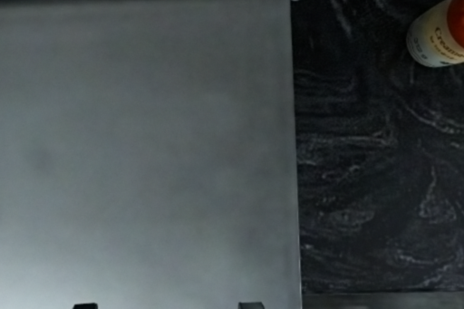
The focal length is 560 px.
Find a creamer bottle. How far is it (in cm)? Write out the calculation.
Location: (435, 49)
Edge pixels: (425, 12), (450, 65)
Size in the image = sqrt((450 - 425)**2 + (65 - 12)**2) = 59 px
Actual size ~ 7.1 cm
Depth = focal length * actual size / size in the image = 560 * 7.1 / 59 = 67.4 cm
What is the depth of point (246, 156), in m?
0.304
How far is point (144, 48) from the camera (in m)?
0.310
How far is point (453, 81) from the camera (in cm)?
73.5
